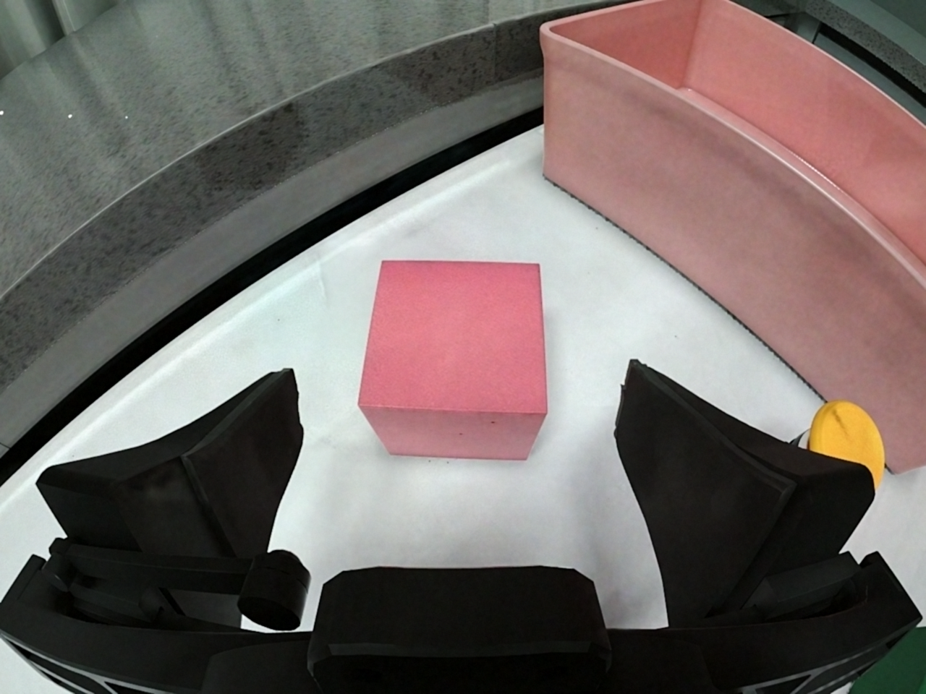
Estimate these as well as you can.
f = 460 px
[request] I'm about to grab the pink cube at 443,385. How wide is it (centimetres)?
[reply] 6.0 cm
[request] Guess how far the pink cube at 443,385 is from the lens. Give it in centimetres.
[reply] 14.4 cm
